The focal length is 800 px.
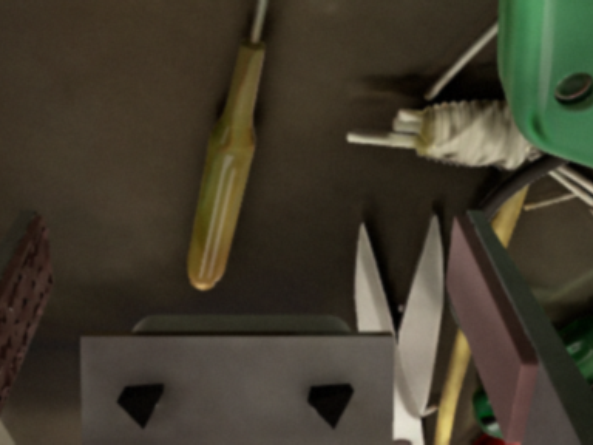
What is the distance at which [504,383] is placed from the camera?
0.15 meters

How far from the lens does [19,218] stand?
0.583ft

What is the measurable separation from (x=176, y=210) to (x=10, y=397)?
0.459 ft

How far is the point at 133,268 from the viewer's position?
0.31 meters

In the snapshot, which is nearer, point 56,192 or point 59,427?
point 56,192

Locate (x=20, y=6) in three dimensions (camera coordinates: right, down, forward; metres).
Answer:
(-0.085, -0.066, 0.242)

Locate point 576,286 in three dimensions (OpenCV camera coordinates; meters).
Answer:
(0.116, 0.027, 0.335)

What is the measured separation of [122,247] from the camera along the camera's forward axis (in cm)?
30.6

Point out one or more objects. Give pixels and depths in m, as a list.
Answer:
- thin white rod (456, 70): 0.265 m
- black power cord (547, 163): 0.273 m
- yellow rod (456, 374): 0.362 m

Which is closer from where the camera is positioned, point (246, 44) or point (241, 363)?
point (241, 363)

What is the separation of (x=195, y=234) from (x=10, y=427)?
6.61 inches

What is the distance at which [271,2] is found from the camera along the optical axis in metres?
0.25

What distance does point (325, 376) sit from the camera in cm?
6.9

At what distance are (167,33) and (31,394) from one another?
196 millimetres

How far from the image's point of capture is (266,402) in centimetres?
6.9

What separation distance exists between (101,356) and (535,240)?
0.27 metres

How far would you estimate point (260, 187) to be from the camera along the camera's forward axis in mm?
296

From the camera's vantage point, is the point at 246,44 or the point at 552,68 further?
the point at 246,44
